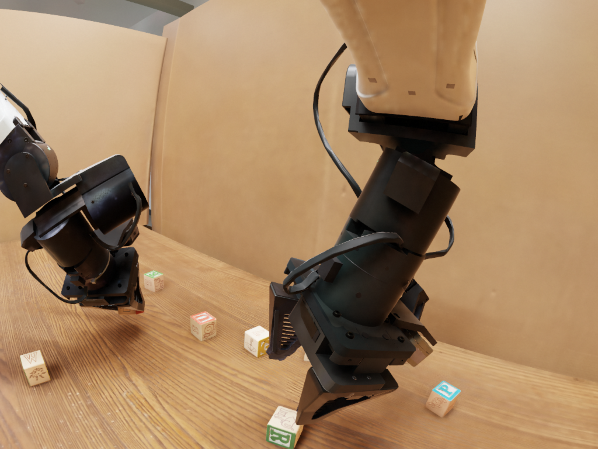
Q: Give me the depth of the alphabet block @ column 204, row 320.
A: 429 millimeters
Q: whether point column 486, row 166 is farther from the viewer than point column 359, row 154
Yes or no?
A: no
Q: Quick one: depth of point column 406, row 51?
A: 82 millimeters
